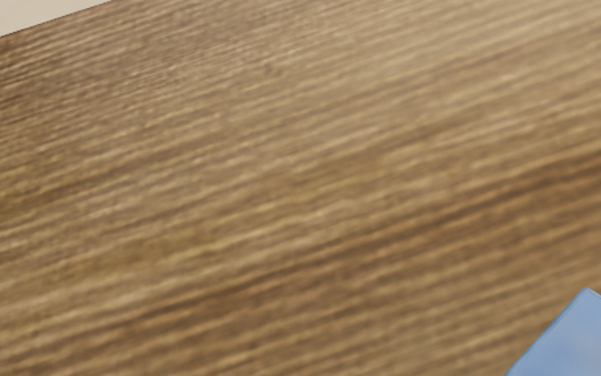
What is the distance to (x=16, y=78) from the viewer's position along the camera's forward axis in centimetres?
32.6

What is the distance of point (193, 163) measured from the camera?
0.981 feet

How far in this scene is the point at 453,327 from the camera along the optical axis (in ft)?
0.852

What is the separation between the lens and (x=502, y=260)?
0.269 meters

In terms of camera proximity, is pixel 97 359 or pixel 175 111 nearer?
pixel 97 359

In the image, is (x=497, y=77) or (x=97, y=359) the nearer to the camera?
(x=97, y=359)

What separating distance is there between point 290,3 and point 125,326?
0.110m

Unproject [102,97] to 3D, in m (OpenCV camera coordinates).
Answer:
(-0.053, -0.024, 0.318)

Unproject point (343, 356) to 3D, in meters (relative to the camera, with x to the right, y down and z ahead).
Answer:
(0.009, 0.037, 0.258)

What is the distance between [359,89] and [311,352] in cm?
7.9

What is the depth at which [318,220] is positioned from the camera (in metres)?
0.283

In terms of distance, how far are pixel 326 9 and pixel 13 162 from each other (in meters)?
0.094

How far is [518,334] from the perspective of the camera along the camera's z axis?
10.11 inches

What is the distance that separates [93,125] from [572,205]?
124 mm

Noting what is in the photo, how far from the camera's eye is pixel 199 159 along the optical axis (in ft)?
0.983

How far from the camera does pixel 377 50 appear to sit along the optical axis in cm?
31.6

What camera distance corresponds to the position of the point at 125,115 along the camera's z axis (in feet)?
1.025

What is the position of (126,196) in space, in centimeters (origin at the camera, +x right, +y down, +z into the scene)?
(-4.3, 0.2, 29.5)

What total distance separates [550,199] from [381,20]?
75 mm

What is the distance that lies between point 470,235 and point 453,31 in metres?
0.068

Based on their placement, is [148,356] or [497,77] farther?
[497,77]
